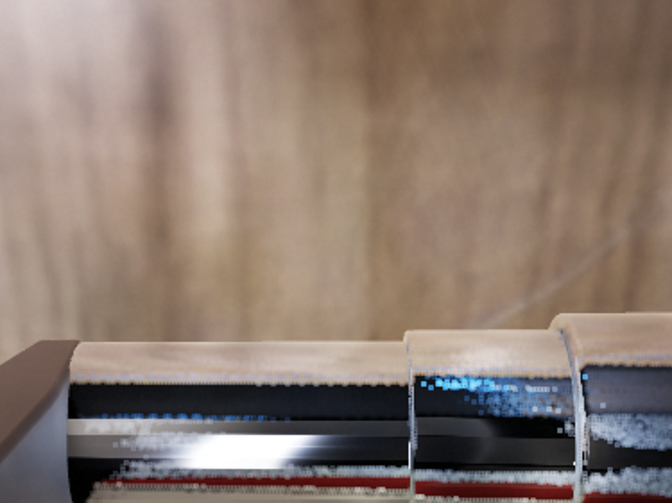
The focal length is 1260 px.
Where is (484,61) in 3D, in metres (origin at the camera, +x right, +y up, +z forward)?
(0.018, 0.023, 0.151)

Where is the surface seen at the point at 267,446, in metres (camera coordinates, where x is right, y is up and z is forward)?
(-0.005, -0.015, 0.097)

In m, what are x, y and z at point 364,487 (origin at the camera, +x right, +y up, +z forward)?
(0.002, -0.018, 0.098)

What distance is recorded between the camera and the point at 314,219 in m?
0.160

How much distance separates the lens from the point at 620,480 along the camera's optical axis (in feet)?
0.312

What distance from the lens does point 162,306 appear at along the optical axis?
0.164 metres

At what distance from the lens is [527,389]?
0.318 ft

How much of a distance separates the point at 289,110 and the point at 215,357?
0.058m

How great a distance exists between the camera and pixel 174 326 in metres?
0.166

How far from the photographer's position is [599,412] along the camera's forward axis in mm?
95

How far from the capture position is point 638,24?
15.0 centimetres

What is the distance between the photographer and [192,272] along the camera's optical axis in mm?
162

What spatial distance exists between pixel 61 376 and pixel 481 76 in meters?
0.074

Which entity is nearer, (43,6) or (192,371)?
(192,371)

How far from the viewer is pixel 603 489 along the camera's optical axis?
0.095 metres

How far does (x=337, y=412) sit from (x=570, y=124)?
0.071 metres

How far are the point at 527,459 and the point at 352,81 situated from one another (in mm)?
67

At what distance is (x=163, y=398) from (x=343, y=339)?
0.237 feet

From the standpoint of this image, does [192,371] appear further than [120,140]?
No

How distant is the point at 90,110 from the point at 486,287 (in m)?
0.056

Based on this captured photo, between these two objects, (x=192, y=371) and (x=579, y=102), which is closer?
(x=192, y=371)
